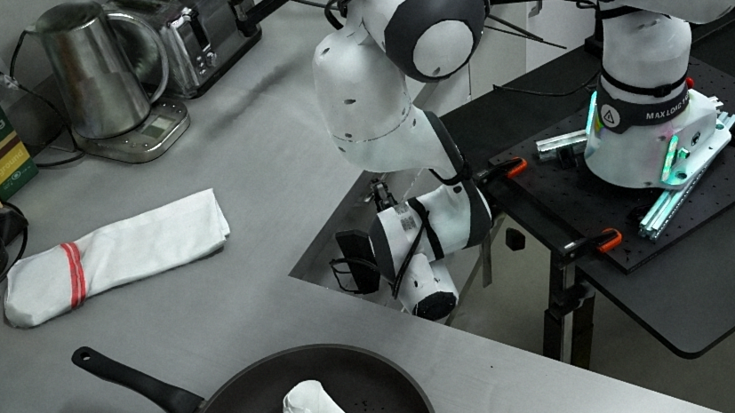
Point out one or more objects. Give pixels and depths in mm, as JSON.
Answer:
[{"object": "steel kettle", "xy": [88, 62], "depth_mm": 1354}]

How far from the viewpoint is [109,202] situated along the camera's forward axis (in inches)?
53.80

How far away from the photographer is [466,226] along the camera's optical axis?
3.592ft

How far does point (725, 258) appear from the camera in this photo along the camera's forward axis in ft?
3.43

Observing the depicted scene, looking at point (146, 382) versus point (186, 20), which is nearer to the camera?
point (146, 382)

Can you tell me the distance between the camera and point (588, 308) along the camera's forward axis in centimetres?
132.2

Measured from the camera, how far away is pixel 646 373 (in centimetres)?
201.6

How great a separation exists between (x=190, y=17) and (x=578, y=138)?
0.76m

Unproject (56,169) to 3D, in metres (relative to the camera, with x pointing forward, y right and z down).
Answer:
(1.460, -0.589, -0.071)

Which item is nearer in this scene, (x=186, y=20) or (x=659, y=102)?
(x=659, y=102)

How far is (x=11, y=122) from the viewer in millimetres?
1432

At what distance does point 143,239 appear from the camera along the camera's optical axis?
1.27 m

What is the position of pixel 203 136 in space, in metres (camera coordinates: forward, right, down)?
(1.473, -0.313, -0.135)

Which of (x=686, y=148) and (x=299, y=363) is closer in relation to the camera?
(x=299, y=363)

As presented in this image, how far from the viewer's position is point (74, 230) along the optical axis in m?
1.33

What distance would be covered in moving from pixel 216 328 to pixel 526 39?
1409 millimetres

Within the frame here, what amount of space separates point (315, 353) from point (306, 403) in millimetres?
67

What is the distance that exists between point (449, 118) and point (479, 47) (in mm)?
539
